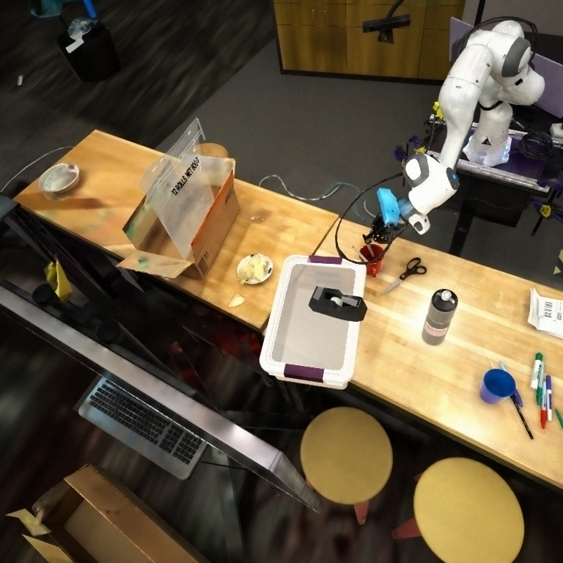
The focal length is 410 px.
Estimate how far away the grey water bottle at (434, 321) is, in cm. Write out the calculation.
Actual span ≈ 7.1 cm
Edge pixels: (425, 318), (449, 326)
Apparent span = √((449 - 425)² + (326 - 318)²) = 25 px
Distance from the camera = focal length × actual span / apparent span = 410 × 7.1 / 25 = 116.4 cm
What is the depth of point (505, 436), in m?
1.143
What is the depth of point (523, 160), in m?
1.744
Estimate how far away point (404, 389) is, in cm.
125.6
